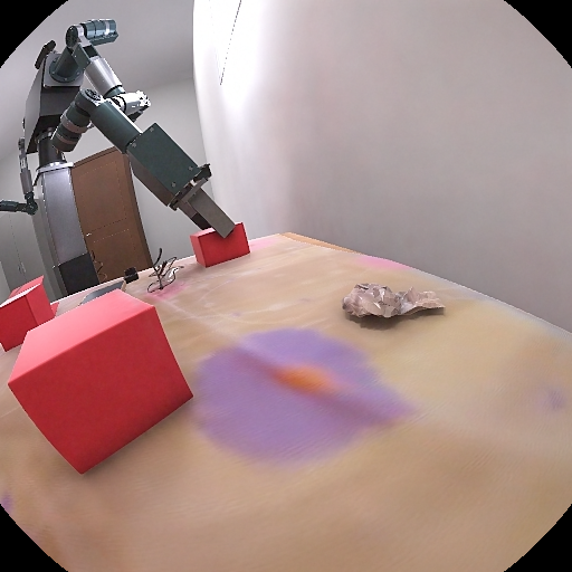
[request] How far into the scene is the red box at (203, 242), counting from the camera?
A. 160 mm B. 82 mm C. 603 mm D. 311 mm
[reply] D
[request] If I'm looking through this camera, how far away is the surface at (260, 392)?
A. 51 mm B. 14 mm C. 95 mm D. 27 mm
[reply] C
[request] Quick one: depth of the crumpled wrapper at (360, 306)?
A. 346 mm B. 128 mm C. 211 mm D. 78 mm
[reply] B
[request] Could you tell me how far apart the red box at (203, 242) and the surface at (289, 460) really are?
A. 292 mm B. 450 mm C. 695 mm
[reply] A
[request] Give me the range from the camera to the surface at (289, 460).
A. 64 mm B. 109 mm
[reply] A
[request] I'm trying to figure out how much farther back the surface at (277, 351) is than the surface at (240, 442). Any idea?
A. 49 mm B. 72 mm
[reply] A
[request] From the camera's point of view, which is nearer: the surface at (277, 266) or the surface at (380, 277)?
A. the surface at (277, 266) B. the surface at (380, 277)
[reply] B
[request] Tell me how far into the scene the surface at (256, 458) sits, measured from the camera.
A. 18 mm B. 66 mm C. 34 mm D. 9 mm
[reply] B
